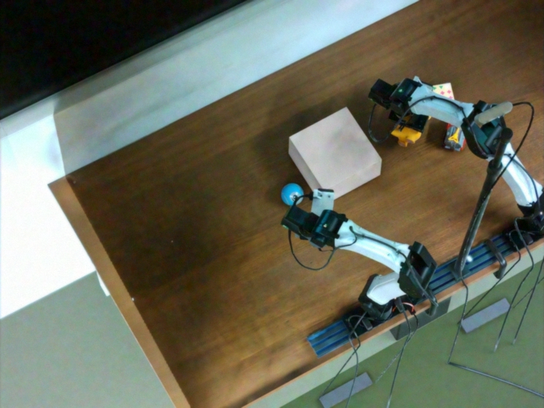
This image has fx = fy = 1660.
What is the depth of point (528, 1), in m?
4.794
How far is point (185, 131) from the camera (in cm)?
463.5
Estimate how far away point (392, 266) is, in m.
4.003
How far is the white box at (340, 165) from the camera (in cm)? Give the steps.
True size: about 20.9 cm
Edge pixels: (316, 122), (353, 189)
Apparent size = sqrt((353 - 316)^2 + (189 - 122)^2) = 77 px
Distance from the camera = focal length * true size / apparent size = 1660 * 20.9 / 77 = 450.6 cm
